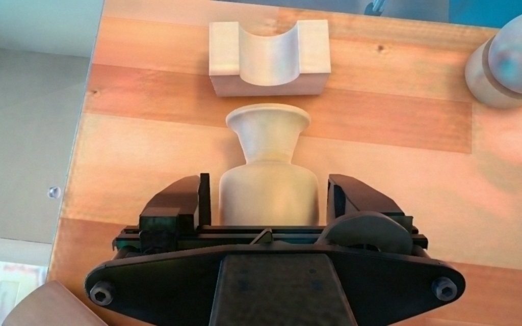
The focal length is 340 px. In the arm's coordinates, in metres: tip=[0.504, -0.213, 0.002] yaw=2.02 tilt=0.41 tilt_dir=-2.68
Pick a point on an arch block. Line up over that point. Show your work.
Arch block: pixel (262, 60)
Spot straight below the gripper: (268, 204)
Gap right in the picture ≈ -0.004 m
Gap up in the picture ≈ 0.077 m
Picture right, in the arm's axes = (cos(yaw), sin(yaw)) = (cos(2.02), sin(2.02)) = (-0.434, 0.901)
Picture up, in the arm's axes = (-sin(yaw), cos(yaw)) = (-0.901, -0.434)
Move = gap right × picture right + gap up × picture up = -0.004 × (-0.434, 0.901) + 0.077 × (-0.901, -0.434) = (-0.068, -0.037) m
Target = tip + move = (0.504, -0.213) + (-0.068, -0.037) = (0.436, -0.250) m
Distance to move = √((-0.068)² + (-0.037)²) = 0.077 m
Lined up to begin with (within 0.02 m)? 0.077 ≥ 0.02, so no
